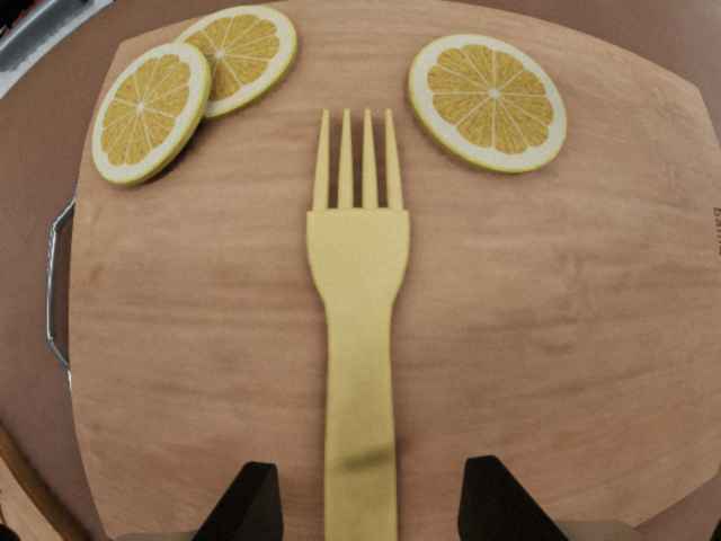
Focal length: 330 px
If I'm looking through this camera, how far away is the yellow fork at (x=355, y=427)? [cm]
=> It's about 8.2 centimetres away.
What's the depth of the lemon slice at (x=491, y=94) in this frame? [cm]
=> Roughly 9.1 centimetres from the viewpoint.
Is the spot at pixel (x=400, y=358) in excess of 19 centimetres from the lens? Yes or no?
=> No
